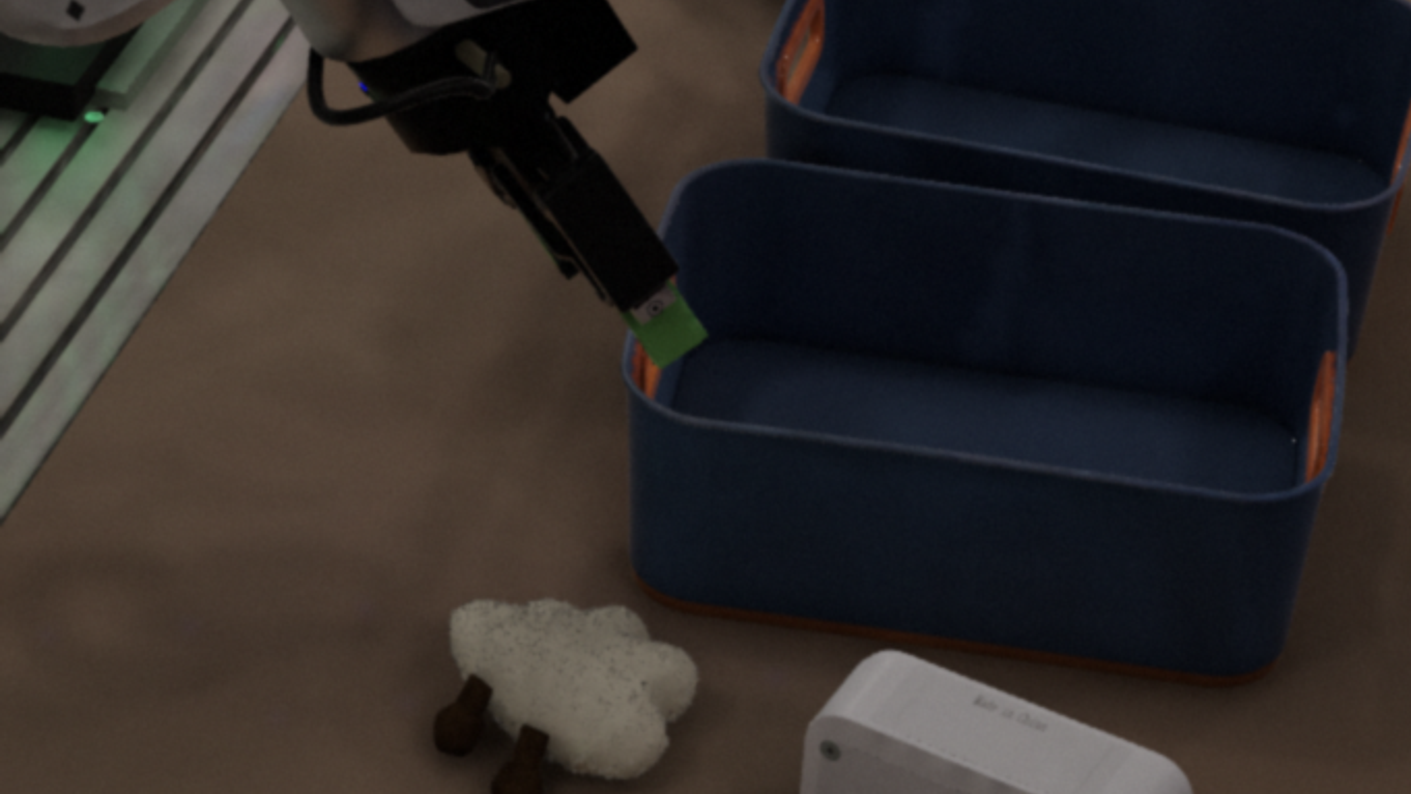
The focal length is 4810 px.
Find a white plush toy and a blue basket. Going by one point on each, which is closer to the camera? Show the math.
White plush toy: at (556, 683), depth ≈ 178.3 cm
Blue basket: at (825, 426), depth ≈ 198.4 cm
Comparison: 178.3 < 198.4
Closer: white plush toy
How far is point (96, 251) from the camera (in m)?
2.350
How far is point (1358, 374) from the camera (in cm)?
207.1
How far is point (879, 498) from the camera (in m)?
1.843
